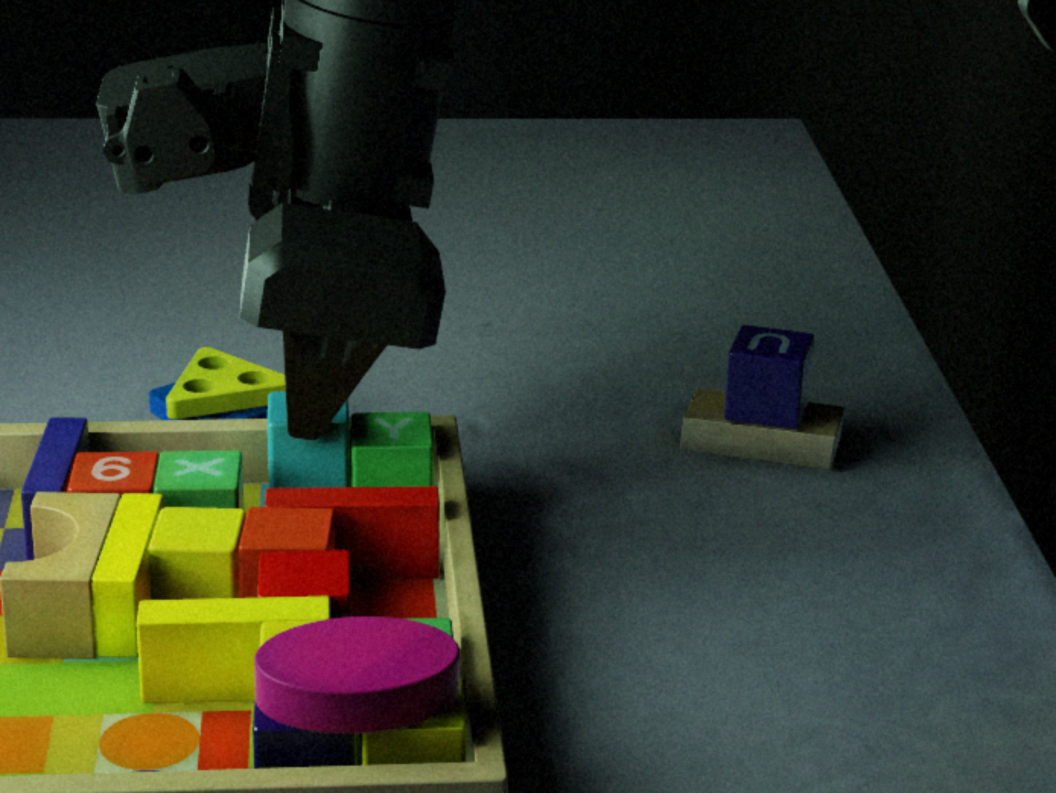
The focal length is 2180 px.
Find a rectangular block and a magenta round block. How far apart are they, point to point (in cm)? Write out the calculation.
Rectangular block: at (817, 423), depth ≈ 84.8 cm
Magenta round block: at (306, 671), depth ≈ 61.6 cm
Offset across the image ≈ 19.2 cm
Depth offset = 84.8 - 61.6 = 23.2 cm
Total distance = √(offset across the image² + depth offset²) = √(19.2² + 23.2²) = 30.1 cm
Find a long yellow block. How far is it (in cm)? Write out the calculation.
Location: (189, 661)
Edges: (233, 598), (235, 701)
Apparent size = √((235 - 233)² + (701 - 598)²) = 103 px
True size ≈ 3.2 cm
Distance from the camera = focal length · true size / apparent size = 2180 · 3.2 / 103 = 67.7 cm
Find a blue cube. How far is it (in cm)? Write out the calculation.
Location: (782, 394)
Edges: (762, 425), (774, 328)
Apparent size = √((774 - 762)² + (425 - 328)²) = 98 px
True size ≈ 4.0 cm
Distance from the camera = focal length · true size / apparent size = 2180 · 4.0 / 98 = 89.0 cm
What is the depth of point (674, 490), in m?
0.828
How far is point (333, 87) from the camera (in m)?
0.711
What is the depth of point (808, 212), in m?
1.109
